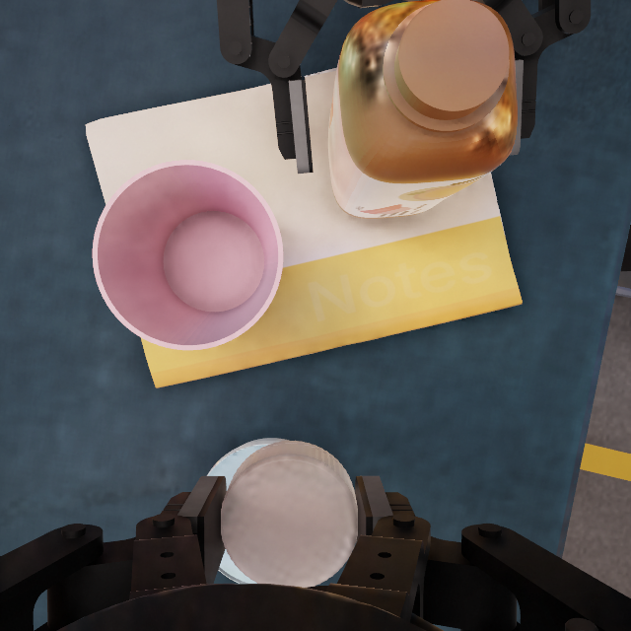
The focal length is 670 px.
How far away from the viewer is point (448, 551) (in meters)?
0.148

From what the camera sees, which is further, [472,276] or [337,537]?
[472,276]

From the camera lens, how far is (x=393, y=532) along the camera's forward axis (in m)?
0.146

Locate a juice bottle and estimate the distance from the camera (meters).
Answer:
(444, 60), 0.194 meters

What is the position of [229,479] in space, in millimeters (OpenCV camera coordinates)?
(-46, 87, 357)

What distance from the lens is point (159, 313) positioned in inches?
12.22

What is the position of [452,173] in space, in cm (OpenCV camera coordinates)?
(4.6, -4.8, 22.8)

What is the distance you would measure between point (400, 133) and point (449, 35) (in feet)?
0.104

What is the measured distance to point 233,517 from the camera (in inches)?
7.27

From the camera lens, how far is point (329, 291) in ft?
1.214

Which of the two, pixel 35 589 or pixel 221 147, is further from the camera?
pixel 221 147

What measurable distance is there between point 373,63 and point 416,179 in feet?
0.137

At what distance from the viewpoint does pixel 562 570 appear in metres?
0.127

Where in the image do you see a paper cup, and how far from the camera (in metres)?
[196, 275], 0.356 metres

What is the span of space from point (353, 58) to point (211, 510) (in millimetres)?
148

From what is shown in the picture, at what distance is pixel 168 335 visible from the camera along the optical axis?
0.283 metres

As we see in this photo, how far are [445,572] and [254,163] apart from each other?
0.880 feet

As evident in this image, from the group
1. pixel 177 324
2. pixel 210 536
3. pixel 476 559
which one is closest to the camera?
pixel 476 559

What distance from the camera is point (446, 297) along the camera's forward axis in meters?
0.369
